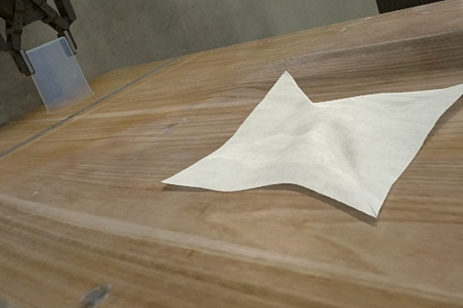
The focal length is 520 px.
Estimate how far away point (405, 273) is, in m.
0.17
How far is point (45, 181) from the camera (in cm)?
44.8
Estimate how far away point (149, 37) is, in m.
1.03
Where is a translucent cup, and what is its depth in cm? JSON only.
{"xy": [49, 58], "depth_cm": 73.2}
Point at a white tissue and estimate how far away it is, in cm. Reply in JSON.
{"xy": [387, 129], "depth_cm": 27.2}
